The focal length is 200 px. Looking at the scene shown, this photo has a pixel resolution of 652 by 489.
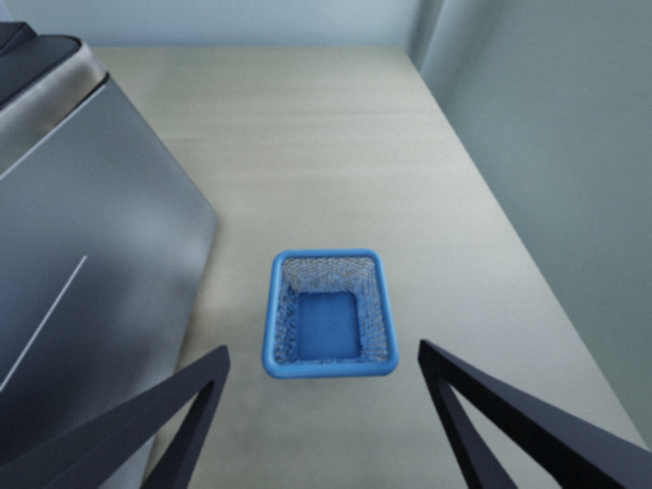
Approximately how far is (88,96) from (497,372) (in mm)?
385

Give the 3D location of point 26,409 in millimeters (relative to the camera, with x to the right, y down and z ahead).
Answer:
(-139, 77, 91)

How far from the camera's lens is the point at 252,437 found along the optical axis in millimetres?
166

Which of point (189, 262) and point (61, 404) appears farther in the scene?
point (189, 262)

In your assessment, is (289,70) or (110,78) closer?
(110,78)

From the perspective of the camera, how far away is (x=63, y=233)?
106 mm

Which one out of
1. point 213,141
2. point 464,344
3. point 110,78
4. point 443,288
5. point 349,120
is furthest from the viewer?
point 349,120

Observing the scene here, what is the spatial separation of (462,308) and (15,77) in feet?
1.209

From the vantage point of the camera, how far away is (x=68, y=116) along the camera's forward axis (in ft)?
0.360

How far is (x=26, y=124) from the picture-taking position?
0.094 metres

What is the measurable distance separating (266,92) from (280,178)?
289 millimetres

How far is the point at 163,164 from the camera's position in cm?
17.6

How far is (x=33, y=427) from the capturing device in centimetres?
9.4

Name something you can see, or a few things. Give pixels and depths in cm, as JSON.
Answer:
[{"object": "blue mesh pen holder", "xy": [327, 350], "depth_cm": 19.4}]

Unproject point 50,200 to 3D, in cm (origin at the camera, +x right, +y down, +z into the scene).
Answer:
(-14.2, -2.3, 10.1)

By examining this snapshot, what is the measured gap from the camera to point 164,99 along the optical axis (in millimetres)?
435

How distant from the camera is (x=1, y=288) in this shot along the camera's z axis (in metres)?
0.085

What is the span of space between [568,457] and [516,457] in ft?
0.670
